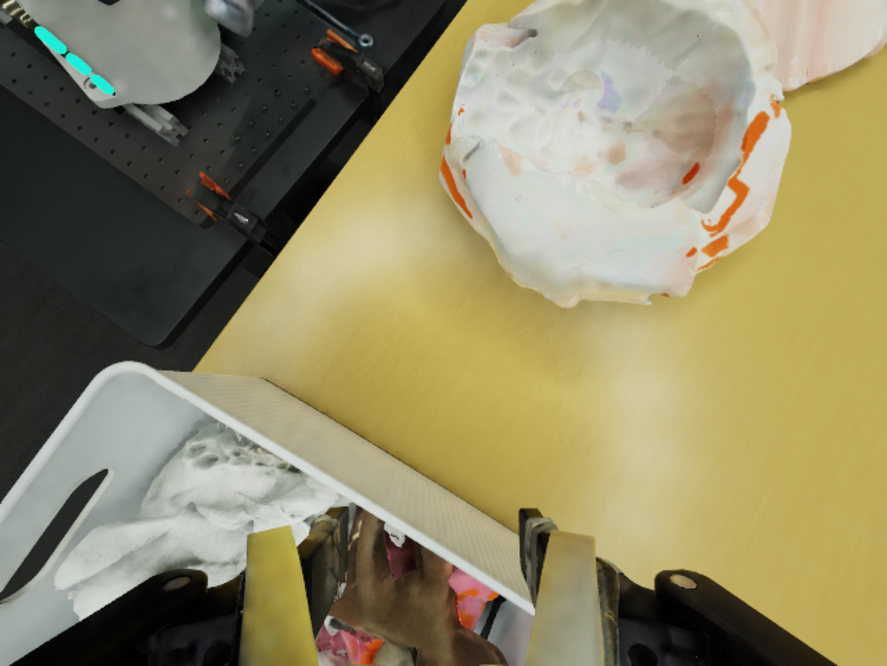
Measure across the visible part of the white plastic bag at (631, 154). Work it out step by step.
Actual span ≈ 30.3 cm
Opposite edges: (442, 154), (786, 154)
Span in pixels = 786 - 442 = 344 px
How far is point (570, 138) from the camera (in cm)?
37.6
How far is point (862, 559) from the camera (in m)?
0.362
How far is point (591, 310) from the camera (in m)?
0.384
